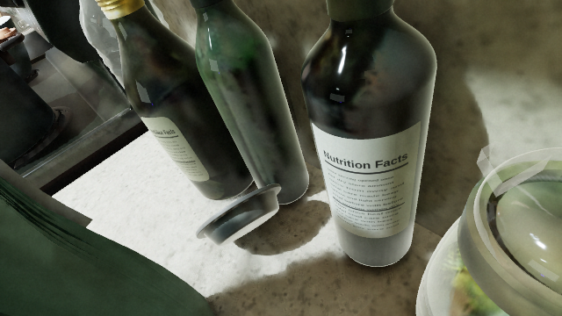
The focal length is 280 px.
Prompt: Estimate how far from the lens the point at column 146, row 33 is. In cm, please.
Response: About 24.7 cm from the camera.

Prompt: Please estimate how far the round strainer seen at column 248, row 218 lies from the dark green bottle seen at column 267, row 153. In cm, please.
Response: Looks like 6.6 cm.

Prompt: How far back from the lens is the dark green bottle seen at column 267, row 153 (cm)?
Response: Maybe 28.2 cm.

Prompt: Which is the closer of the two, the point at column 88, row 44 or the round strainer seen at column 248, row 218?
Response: The round strainer seen at column 248, row 218 is nearer the lens.

